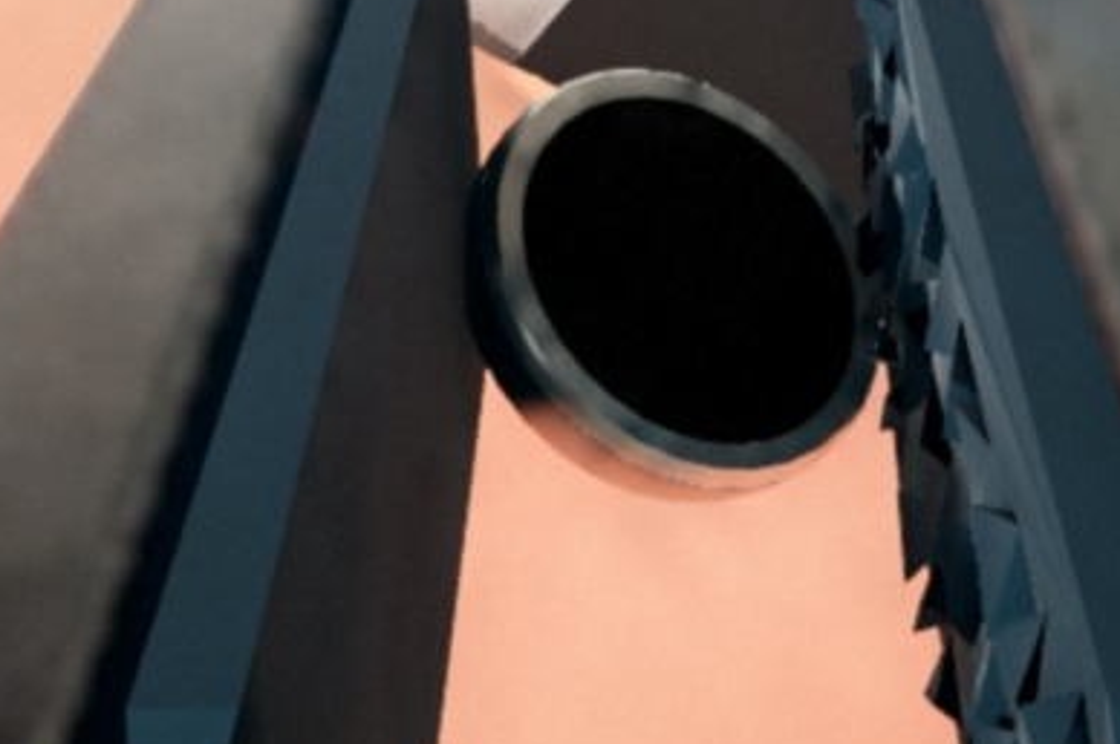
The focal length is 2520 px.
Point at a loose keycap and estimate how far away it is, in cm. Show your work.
Pixel: (616, 206)
Edge pixels: (506, 130), (828, 451)
Size in pixels = sqrt((828 - 506)^2 + (451 - 130)^2) = 455 px
Actual size: about 1.6 cm
Depth = focal length * actual size / size in pixels = 2520 * 1.6 / 455 = 8.9 cm
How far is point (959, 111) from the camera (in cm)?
6.9
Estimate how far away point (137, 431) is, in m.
0.054
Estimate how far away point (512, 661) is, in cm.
15.1
